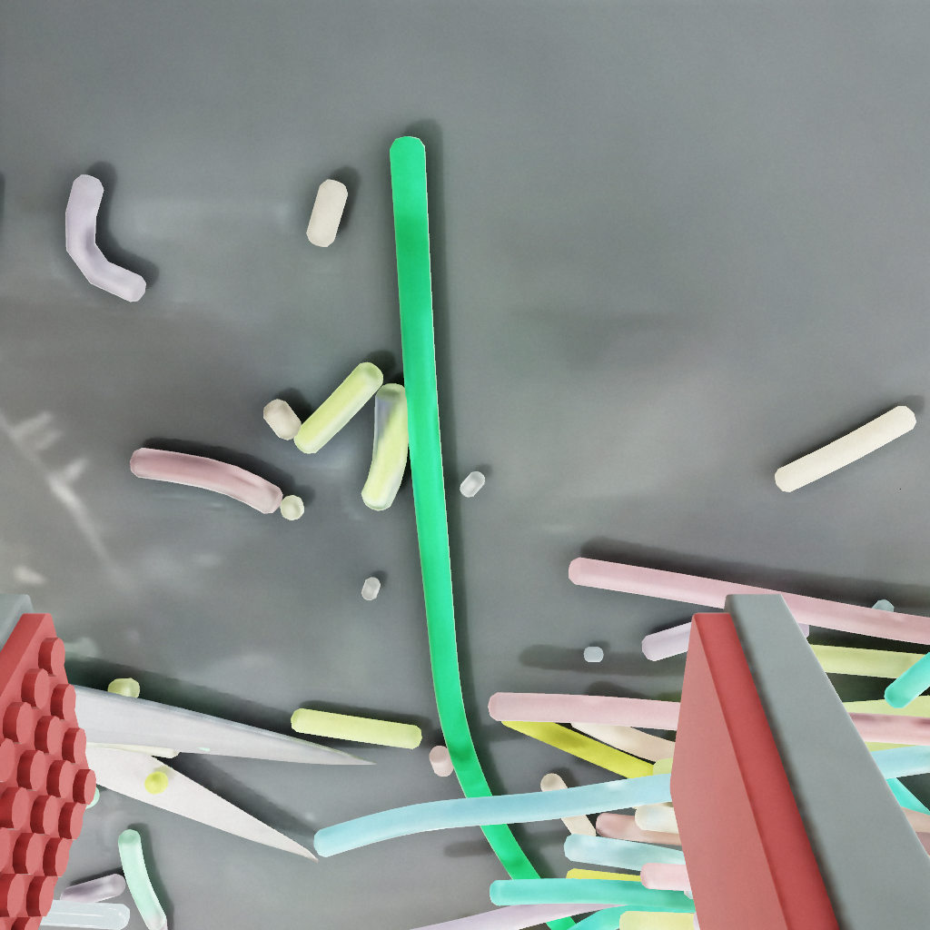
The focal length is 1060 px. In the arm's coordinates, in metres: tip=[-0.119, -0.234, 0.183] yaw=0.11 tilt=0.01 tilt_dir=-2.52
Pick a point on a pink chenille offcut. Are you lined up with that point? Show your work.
Pink chenille offcut: at (243, 479)
Where the gripper would land: (435, 219)
Error right in the picture: about -0.045 m
Error up in the picture: about -0.059 m
Picture right, in the arm's axes = (cos(yaw), sin(yaw)) = (cos(0.11), sin(0.11)) = (0.994, 0.110)
Picture up, in the arm's axes = (-sin(yaw), cos(yaw)) = (-0.110, 0.994)
Move = error right * picture right + error up * picture up = -0.045 * (0.994, 0.110) + (-0.059) * (-0.110, 0.994) = (-0.038, -0.064) m
Target = tip + move = (-0.119, -0.234) + (-0.038, -0.064) = (-0.157, -0.298) m
Distance to move = sqrt((-0.038)^2 + (-0.064)^2) = 0.074 m
Lined up (within 0.02 m)? 0.074 >= 0.02, so no
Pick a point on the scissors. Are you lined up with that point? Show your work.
Scissors: at (108, 711)
Where the gripper would land: (435, 219)
Error right in the picture: about -0.086 m
Error up in the picture: about -0.128 m
Picture right, in the arm's axes = (cos(yaw), sin(yaw)) = (cos(0.11), sin(0.11)) = (0.994, 0.110)
Picture up, in the arm's axes = (-sin(yaw), cos(yaw)) = (-0.110, 0.994)
Move = error right * picture right + error up * picture up = -0.086 * (0.994, 0.110) + (-0.128) * (-0.110, 0.994) = (-0.071, -0.137) m
Target = tip + move = (-0.119, -0.234) + (-0.071, -0.137) = (-0.190, -0.371) m
Distance to move = sqrt((-0.071)^2 + (-0.137)^2) = 0.154 m
Lined up (within 0.02 m)? 0.154 >= 0.02, so no
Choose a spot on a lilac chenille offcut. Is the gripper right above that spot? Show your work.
Lilac chenille offcut: at (93, 270)
Where the gripper would land: (435, 219)
Error right in the picture: about -0.069 m
Error up in the picture: about -0.009 m
Picture right, in the arm's axes = (cos(yaw), sin(yaw)) = (cos(0.11), sin(0.11)) = (0.994, 0.110)
Picture up, in the arm's axes = (-sin(yaw), cos(yaw)) = (-0.110, 0.994)
Move = error right * picture right + error up * picture up = -0.069 * (0.994, 0.110) + (-0.009) * (-0.110, 0.994) = (-0.068, -0.017) m
Target = tip + move = (-0.119, -0.234) + (-0.068, -0.017) = (-0.187, -0.251) m
Distance to move = sqrt((-0.068)^2 + (-0.017)^2) = 0.070 m
Lined up (within 0.02 m)? 0.070 >= 0.02, so no
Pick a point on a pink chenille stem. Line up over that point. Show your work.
Pink chenille stem: at (605, 711)
Where the gripper would land: (435, 219)
Error right in the picture: about 0.042 m
Error up in the picture: about -0.121 m
Picture right, in the arm's axes = (cos(yaw), sin(yaw)) = (cos(0.11), sin(0.11)) = (0.994, 0.110)
Picture up, in the arm's axes = (-sin(yaw), cos(yaw)) = (-0.110, 0.994)
Move = error right * picture right + error up * picture up = 0.042 * (0.994, 0.110) + (-0.121) * (-0.110, 0.994) = (0.055, -0.116) m
Target = tip + move = (-0.119, -0.234) + (0.055, -0.116) = (-0.064, -0.350) m
Distance to move = sqrt(0.055^2 + (-0.116)^2) = 0.128 m
Already lined up (within 0.02 m)? 0.128 >= 0.02, so no
